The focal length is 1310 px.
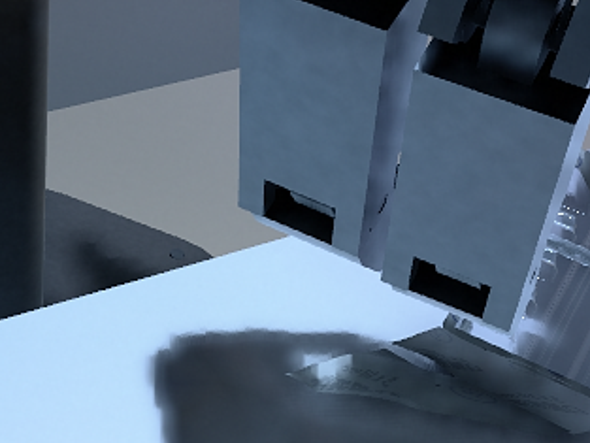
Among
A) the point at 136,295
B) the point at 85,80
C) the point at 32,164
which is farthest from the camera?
the point at 85,80

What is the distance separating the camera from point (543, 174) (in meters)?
0.200

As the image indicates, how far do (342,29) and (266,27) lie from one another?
0.045 ft

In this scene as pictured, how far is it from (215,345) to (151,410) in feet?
0.117

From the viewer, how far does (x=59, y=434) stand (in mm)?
389

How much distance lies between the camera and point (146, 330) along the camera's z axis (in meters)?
0.427

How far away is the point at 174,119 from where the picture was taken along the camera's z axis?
6.147 ft

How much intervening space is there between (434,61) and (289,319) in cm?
25.2

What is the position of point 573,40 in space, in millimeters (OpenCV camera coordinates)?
(37, -24, 182)

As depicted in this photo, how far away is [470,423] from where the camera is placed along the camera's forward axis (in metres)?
0.418

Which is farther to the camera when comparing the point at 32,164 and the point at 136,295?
the point at 32,164

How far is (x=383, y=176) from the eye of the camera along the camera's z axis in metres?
0.231

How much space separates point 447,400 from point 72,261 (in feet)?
2.162

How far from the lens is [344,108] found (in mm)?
212

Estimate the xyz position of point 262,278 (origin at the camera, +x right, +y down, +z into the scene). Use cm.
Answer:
(-1.1, 2.0, 45.5)

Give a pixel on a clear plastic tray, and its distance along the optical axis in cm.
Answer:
(572, 323), 46.0 cm

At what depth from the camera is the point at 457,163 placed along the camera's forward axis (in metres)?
0.207
